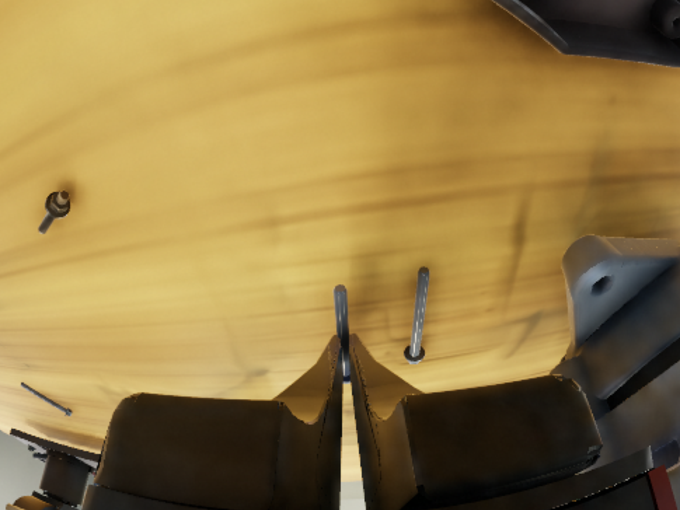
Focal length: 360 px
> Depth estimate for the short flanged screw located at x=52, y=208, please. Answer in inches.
4.0 in.
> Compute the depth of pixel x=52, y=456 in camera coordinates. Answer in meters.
0.298 m.
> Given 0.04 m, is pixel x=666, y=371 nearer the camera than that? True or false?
False.
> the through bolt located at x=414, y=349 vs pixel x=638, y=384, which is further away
The through bolt located at x=414, y=349.
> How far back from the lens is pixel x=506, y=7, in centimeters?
5.7 cm.
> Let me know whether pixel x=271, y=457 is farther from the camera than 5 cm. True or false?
False.
